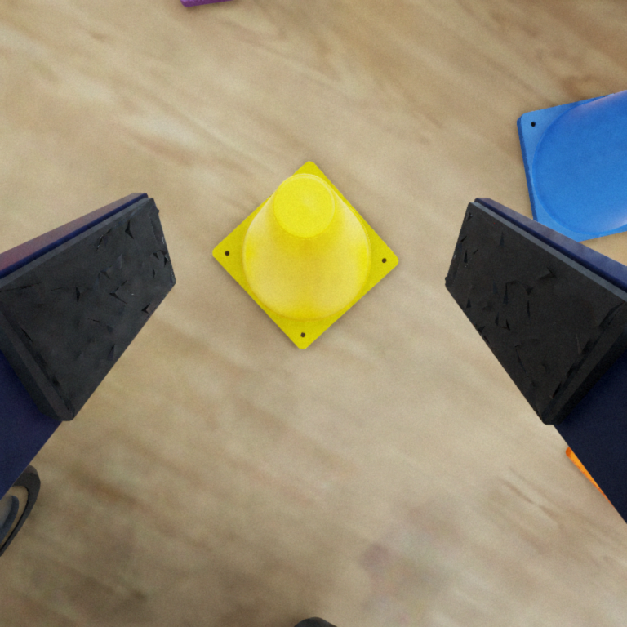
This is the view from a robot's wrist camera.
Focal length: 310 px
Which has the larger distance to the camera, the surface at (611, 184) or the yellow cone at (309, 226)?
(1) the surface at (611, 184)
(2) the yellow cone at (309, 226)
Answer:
(1) the surface at (611, 184)
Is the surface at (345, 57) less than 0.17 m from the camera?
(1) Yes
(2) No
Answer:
(2) No
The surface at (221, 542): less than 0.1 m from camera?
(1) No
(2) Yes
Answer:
(1) No
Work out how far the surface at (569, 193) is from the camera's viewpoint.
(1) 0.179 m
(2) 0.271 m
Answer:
(2) 0.271 m
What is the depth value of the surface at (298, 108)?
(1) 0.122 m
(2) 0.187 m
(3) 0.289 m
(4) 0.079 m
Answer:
(3) 0.289 m
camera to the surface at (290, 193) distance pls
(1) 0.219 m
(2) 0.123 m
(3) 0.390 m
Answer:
(2) 0.123 m
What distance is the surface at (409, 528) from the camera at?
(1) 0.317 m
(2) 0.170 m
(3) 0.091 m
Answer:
(1) 0.317 m
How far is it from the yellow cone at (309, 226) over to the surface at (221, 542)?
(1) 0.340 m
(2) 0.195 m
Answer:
(1) 0.340 m
